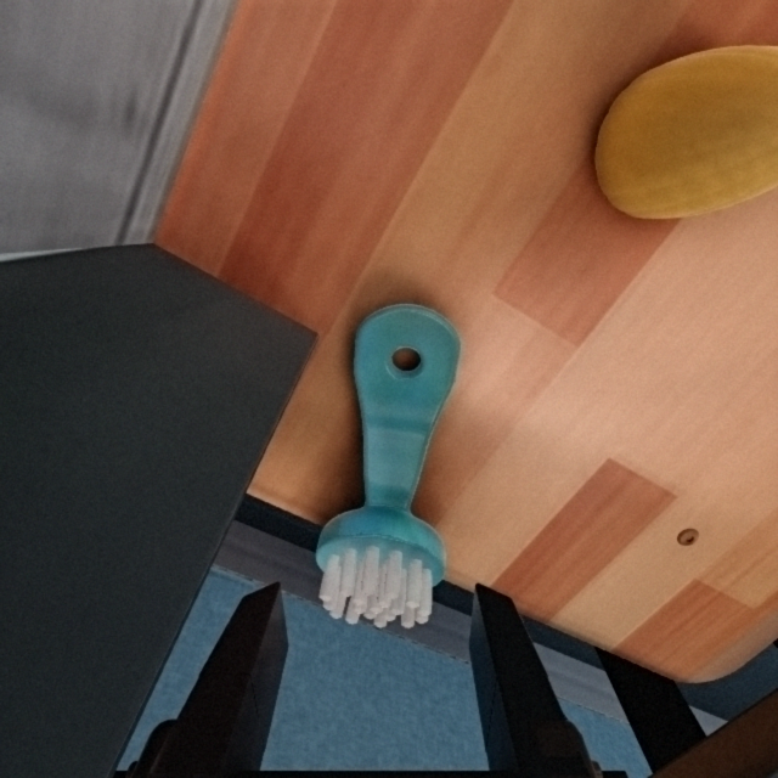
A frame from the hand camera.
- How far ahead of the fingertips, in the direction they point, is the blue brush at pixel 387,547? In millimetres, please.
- 7mm
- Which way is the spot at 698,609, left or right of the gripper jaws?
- right
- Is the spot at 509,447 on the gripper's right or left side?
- right
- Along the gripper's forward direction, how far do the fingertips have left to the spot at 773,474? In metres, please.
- 0.030m
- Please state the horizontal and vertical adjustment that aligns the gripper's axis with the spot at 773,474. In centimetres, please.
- right by 12.9cm, up by 2.4cm
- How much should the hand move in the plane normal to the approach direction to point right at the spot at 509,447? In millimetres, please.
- right by 42mm, up by 35mm
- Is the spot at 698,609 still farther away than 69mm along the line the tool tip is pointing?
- no
